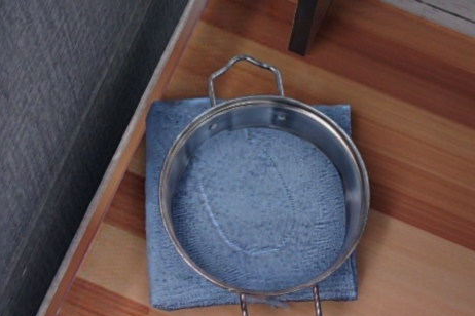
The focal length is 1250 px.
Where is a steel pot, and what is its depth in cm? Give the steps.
Position in the image: (283, 112)
Opposite edges: (169, 148), (353, 251)
Apparent size = √((353 - 169)² + (251 - 148)²) = 211 px
Real size ≈ 9.9 cm
Distance from the camera = focal length · real size / apparent size = 1250 · 9.9 / 211 = 58.6 cm
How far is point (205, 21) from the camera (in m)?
0.646
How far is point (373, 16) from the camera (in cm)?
64.4
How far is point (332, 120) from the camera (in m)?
0.587
